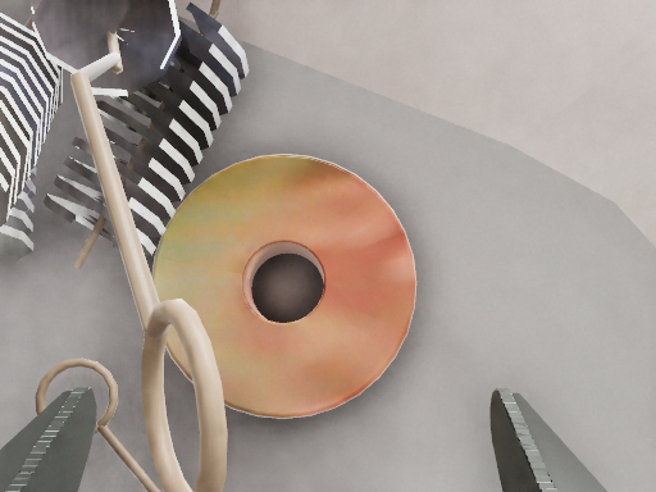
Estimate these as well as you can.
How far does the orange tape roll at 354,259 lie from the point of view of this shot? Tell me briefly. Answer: Maybe 11.8 centimeters.
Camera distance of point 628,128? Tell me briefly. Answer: Roughly 12.5 centimeters.
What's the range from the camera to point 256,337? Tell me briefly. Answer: Approximately 11.6 centimeters.
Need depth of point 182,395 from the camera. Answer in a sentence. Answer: Its depth is about 13.0 centimeters.
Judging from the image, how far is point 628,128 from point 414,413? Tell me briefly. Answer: Roughly 6.4 centimeters in a straight line.
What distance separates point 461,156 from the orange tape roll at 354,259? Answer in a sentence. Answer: It's about 3.4 centimeters.
